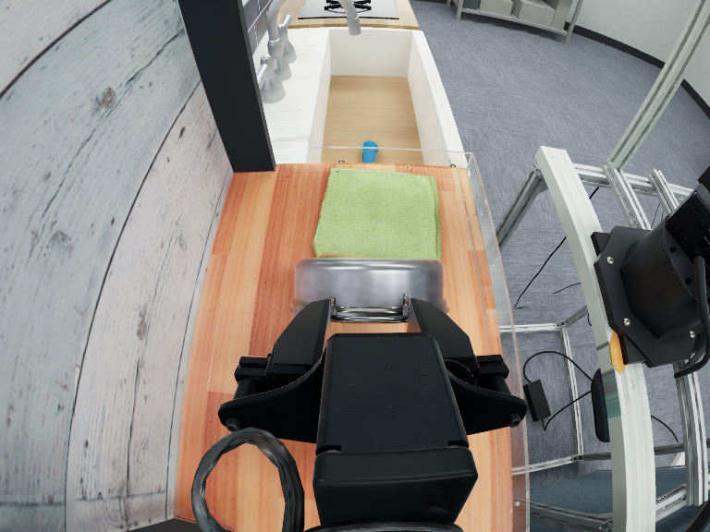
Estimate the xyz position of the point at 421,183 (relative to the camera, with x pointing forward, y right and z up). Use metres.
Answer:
(0.329, 0.065, 0.082)

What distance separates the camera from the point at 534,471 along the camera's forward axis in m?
0.75

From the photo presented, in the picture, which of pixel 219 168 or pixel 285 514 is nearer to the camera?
pixel 285 514

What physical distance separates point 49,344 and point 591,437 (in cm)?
119.5

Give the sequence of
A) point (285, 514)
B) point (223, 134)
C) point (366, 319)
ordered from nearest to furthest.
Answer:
point (285, 514) → point (366, 319) → point (223, 134)

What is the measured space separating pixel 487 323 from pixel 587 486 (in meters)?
0.73

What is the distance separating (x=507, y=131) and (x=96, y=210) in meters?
1.65

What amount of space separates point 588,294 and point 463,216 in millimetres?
149

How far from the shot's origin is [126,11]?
0.414ft

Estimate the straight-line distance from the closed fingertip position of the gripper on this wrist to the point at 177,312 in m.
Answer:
0.16

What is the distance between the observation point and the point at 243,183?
338mm

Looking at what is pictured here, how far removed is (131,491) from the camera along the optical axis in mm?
146

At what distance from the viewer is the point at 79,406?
4.70 inches

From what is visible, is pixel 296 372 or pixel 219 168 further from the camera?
pixel 219 168

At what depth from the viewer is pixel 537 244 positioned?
44.03 inches

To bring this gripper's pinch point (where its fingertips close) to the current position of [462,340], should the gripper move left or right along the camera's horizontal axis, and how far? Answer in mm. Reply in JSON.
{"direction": "right", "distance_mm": 33}

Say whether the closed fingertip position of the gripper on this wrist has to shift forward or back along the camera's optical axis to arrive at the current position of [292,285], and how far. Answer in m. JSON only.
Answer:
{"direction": "forward", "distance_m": 0.120}

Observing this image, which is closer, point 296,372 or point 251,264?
point 296,372

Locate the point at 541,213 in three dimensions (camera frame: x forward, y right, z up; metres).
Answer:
(1.187, 0.719, 0.202)

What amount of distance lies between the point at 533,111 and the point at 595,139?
15.19 inches

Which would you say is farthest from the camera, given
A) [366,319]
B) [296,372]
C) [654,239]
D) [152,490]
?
[654,239]

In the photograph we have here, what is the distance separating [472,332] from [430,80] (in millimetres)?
382

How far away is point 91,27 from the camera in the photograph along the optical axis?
10.5 centimetres

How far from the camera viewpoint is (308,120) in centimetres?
40.0

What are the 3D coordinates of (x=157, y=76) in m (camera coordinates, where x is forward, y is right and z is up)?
(0.177, -0.130, 0.125)

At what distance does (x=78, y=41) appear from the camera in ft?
0.33

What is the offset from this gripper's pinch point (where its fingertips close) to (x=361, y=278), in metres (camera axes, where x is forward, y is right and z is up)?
(0.005, -0.004, 0.018)
